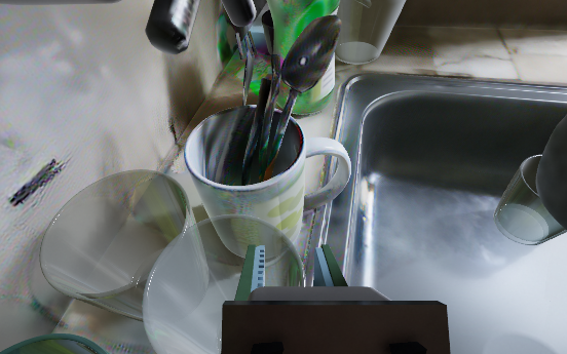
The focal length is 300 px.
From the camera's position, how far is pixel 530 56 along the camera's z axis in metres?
0.430

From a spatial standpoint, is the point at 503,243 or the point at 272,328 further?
the point at 503,243

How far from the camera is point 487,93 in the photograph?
15.00 inches

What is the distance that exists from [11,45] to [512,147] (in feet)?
1.717

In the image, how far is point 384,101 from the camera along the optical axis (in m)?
0.393

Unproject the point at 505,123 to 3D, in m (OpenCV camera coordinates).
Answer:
(0.282, -0.068, 0.394)

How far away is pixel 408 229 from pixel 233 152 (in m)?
0.268

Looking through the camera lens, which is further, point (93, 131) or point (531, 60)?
point (531, 60)

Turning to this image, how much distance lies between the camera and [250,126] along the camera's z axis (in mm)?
235

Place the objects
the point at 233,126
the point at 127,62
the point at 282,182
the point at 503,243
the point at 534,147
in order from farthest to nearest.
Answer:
the point at 534,147, the point at 503,243, the point at 127,62, the point at 233,126, the point at 282,182

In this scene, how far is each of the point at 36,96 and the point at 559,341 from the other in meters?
0.499

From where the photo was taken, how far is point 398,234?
39.5cm

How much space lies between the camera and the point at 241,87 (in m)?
0.418

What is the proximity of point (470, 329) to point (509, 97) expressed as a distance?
27.2cm

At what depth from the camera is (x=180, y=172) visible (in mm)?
321

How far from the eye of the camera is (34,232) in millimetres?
196

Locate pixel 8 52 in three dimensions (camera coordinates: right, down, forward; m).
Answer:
(-0.156, -0.071, 0.165)
